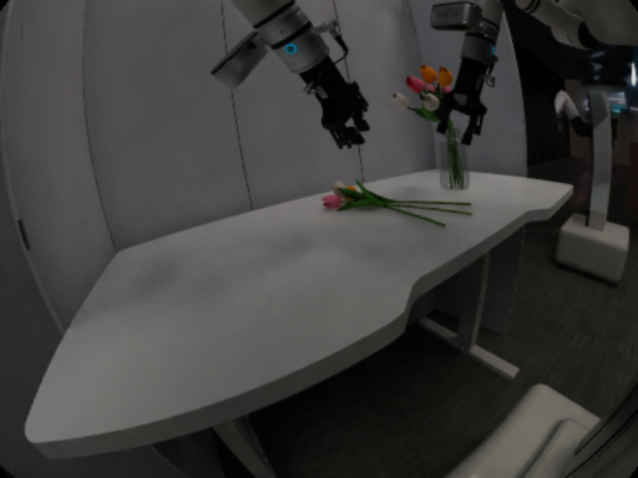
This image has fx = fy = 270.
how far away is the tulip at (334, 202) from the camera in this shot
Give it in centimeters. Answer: 59.8
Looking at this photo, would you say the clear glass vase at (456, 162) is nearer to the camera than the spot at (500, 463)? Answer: No.
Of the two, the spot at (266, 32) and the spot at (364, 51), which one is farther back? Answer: spot at (364, 51)
